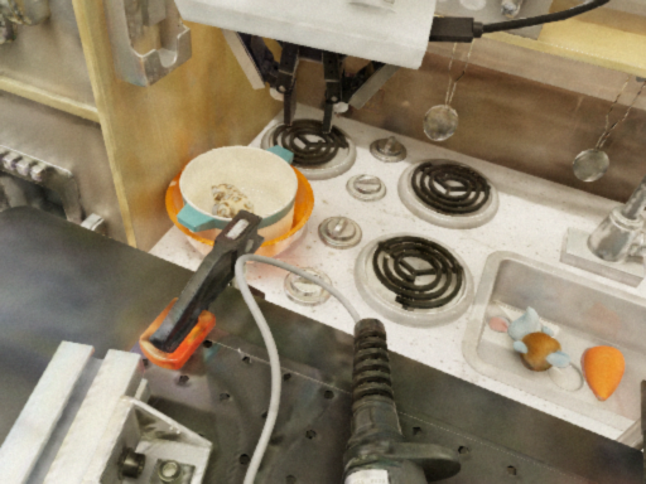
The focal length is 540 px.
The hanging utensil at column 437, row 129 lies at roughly 70.8 centimeters from the camera.
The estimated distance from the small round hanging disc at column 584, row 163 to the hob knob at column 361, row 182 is 27.5 centimeters.
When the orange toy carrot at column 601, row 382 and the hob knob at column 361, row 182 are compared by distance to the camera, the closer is the orange toy carrot.
